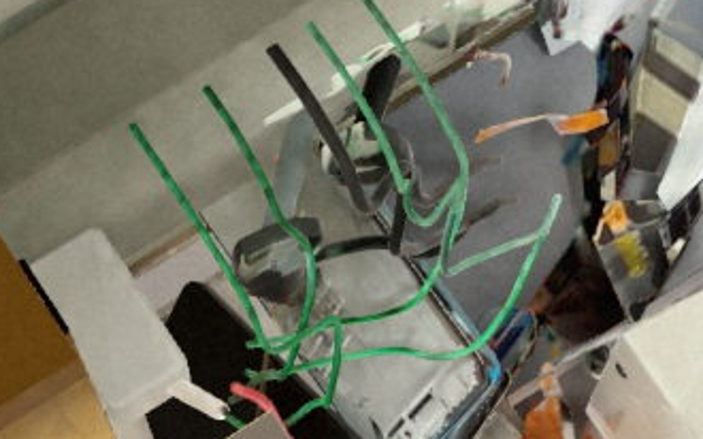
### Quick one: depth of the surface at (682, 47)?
1.30 m

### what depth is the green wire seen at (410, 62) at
0.97 m

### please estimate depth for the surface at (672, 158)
1.28 m

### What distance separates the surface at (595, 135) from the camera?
1.27 m

